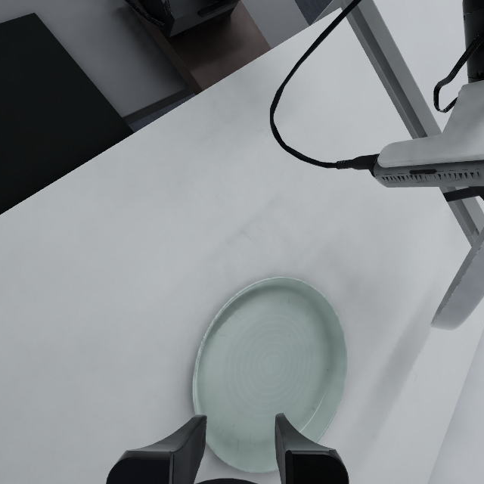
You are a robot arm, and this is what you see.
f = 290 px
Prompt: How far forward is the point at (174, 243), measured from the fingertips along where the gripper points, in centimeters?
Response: About 8.7 cm

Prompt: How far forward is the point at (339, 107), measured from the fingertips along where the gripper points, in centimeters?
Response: About 19.9 cm

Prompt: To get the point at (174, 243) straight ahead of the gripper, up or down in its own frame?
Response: Up

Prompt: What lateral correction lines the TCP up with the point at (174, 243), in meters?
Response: Left by 0.068 m

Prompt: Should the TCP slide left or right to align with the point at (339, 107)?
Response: Right

